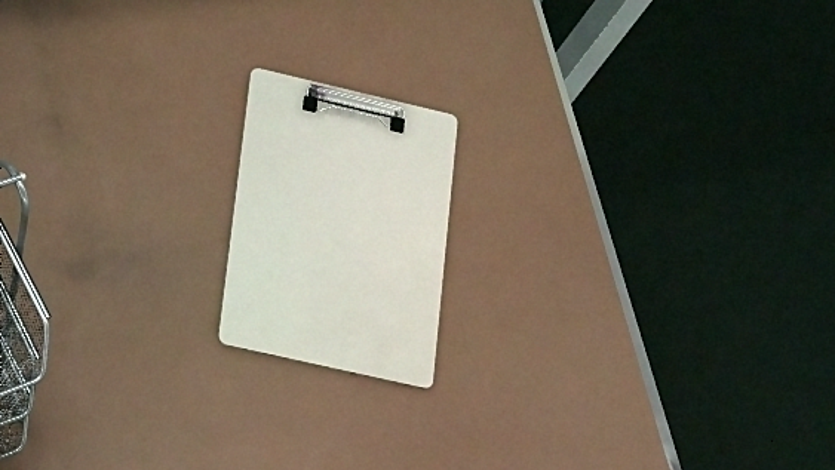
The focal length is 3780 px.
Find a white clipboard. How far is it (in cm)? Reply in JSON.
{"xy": [322, 166], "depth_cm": 378.0}
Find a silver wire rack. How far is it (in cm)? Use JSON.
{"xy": [33, 375], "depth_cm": 341.3}
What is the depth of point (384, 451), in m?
3.683
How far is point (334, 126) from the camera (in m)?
3.802
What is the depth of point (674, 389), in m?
4.687
